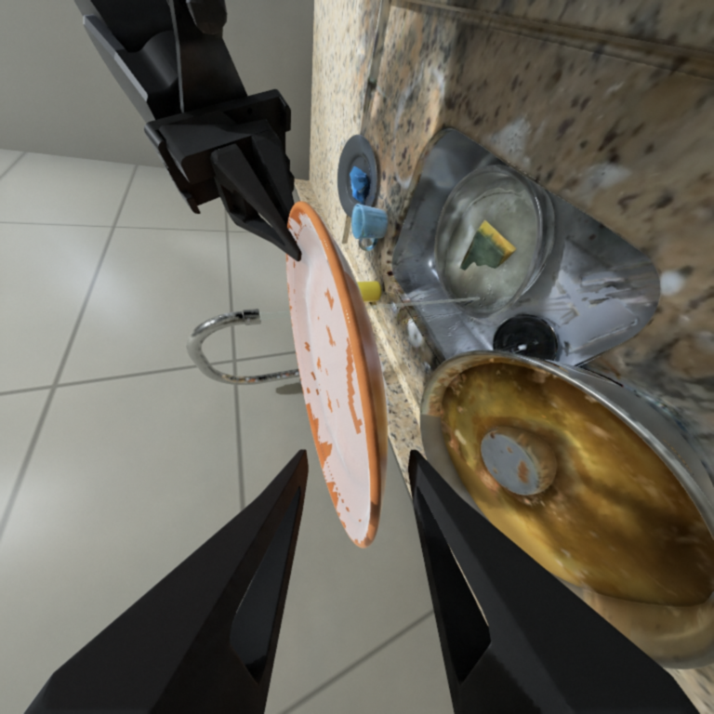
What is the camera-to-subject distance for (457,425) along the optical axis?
0.361m

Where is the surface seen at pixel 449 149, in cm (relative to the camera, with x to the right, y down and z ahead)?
(18.5, -41.6, 43.6)

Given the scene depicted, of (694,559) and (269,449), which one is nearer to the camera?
(694,559)

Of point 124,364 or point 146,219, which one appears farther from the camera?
point 146,219

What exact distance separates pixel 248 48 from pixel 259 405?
1.234m

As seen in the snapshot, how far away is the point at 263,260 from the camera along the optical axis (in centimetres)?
76.3

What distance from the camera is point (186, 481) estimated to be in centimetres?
39.9

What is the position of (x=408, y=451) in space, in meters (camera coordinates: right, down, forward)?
(0.118, 0.215, 0.496)

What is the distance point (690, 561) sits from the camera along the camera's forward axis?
15.8 centimetres

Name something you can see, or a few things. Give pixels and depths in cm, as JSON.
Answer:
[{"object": "orange-rimmed plate", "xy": [349, 455], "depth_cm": 18.0}, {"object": "bowl", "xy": [472, 204], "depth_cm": 45.4}, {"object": "light blue mug", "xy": [369, 223], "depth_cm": 53.9}]

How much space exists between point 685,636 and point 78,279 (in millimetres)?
1122

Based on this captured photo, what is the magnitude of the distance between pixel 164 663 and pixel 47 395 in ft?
2.269

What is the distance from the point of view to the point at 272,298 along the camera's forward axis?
2.225 ft

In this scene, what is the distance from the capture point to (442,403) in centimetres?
38.6

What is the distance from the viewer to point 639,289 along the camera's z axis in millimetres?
299

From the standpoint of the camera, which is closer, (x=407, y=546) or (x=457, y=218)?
(x=407, y=546)

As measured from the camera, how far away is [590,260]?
339mm

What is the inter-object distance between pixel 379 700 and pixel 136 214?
134.0 cm
